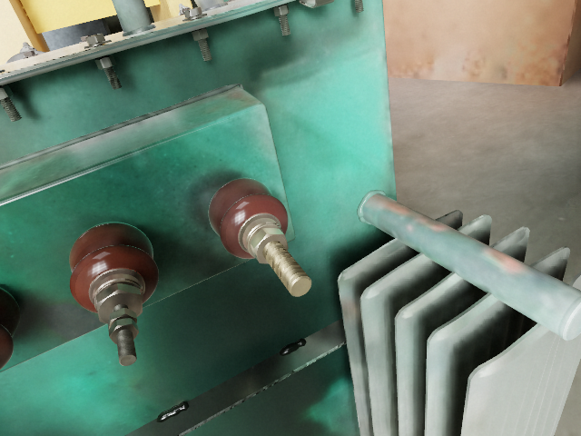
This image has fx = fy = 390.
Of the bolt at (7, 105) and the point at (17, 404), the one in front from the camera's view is the bolt at (7, 105).
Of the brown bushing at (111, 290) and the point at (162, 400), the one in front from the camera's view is the brown bushing at (111, 290).
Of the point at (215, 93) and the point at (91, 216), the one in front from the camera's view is the point at (91, 216).
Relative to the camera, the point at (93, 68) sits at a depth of 36.9 cm.
